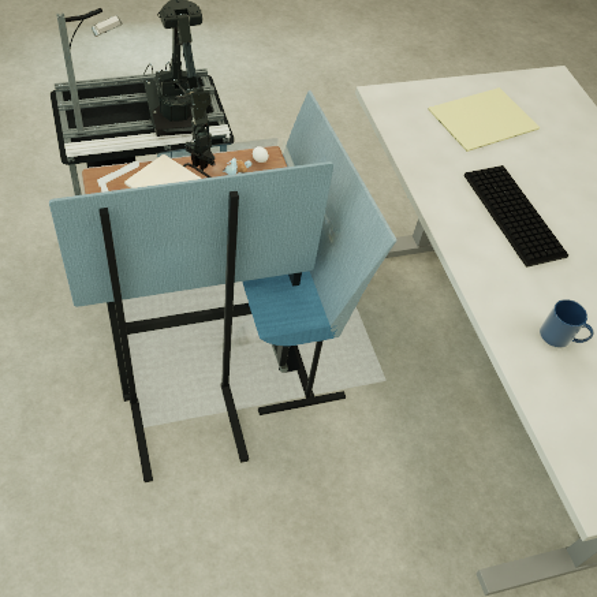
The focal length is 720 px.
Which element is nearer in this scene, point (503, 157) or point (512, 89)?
point (503, 157)

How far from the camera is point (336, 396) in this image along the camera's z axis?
2.44m

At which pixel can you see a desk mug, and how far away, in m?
(558, 332), 1.728 m

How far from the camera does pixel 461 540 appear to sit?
7.182ft

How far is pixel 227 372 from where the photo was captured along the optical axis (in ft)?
7.67

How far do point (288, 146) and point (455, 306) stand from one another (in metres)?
0.93

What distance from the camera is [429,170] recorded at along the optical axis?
6.967ft

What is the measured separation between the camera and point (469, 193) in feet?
6.83

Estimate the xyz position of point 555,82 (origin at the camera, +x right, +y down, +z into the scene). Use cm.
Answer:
(84.4, -70.8, 245.3)

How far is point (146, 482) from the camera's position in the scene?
2.19m

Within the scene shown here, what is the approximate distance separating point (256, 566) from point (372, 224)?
1.04 metres

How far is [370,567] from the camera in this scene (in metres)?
2.11

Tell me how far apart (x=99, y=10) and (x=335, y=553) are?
1653 mm

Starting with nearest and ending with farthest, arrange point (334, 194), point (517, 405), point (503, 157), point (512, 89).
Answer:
point (517, 405) < point (334, 194) < point (503, 157) < point (512, 89)

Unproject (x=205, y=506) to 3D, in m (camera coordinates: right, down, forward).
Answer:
(-0.285, 0.636, 2.165)

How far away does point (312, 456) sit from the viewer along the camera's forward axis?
2.31 meters

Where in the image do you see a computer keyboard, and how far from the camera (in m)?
(506,189), 2.076 m

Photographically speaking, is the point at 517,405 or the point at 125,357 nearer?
the point at 517,405

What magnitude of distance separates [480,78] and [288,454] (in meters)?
1.38
